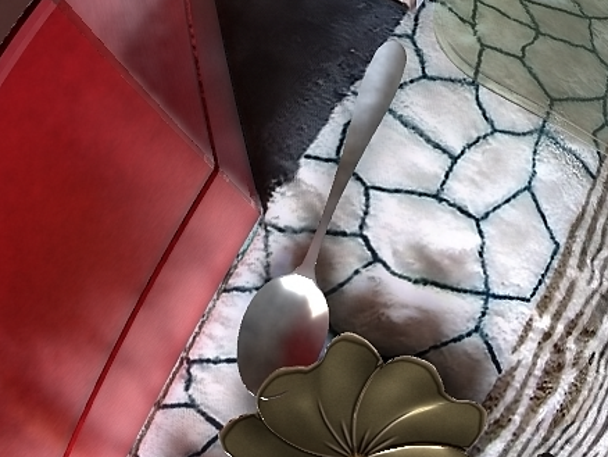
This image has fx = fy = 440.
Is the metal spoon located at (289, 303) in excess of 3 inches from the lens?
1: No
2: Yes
2
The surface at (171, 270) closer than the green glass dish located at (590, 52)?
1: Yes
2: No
1
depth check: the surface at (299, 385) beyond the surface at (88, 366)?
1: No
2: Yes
2
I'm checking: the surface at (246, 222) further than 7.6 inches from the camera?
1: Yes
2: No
2
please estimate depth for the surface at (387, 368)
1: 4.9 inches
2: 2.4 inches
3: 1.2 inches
1
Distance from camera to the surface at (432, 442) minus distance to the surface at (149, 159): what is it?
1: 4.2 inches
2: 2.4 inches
2
